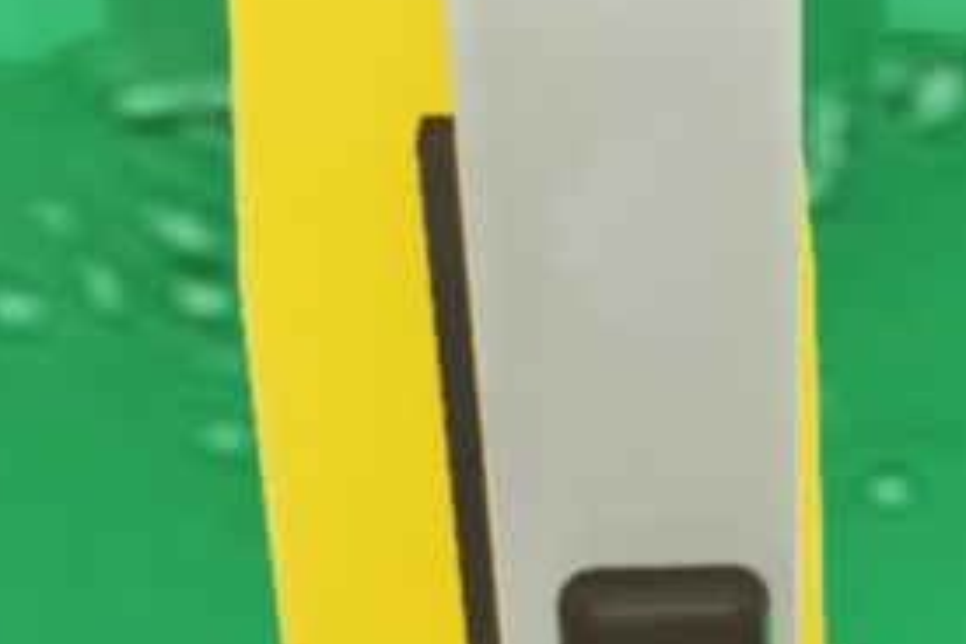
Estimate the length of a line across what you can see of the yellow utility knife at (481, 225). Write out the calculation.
Real size ≈ 2.5 cm
Edge pixels: (238, 231), (808, 217)
Size in pixels = √((808 - 238)² + (231 - 217)²) = 570 px
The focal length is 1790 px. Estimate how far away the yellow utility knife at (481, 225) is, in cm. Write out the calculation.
Depth = focal length × real size / size in pixels = 1790 × 2.5 / 570 = 7.9 cm
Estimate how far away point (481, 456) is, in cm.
8.2
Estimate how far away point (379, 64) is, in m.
0.076
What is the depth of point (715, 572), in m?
0.083
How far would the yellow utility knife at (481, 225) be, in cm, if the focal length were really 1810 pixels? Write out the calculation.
Depth = focal length × real size / size in pixels = 1810 × 2.5 / 570 = 7.9 cm
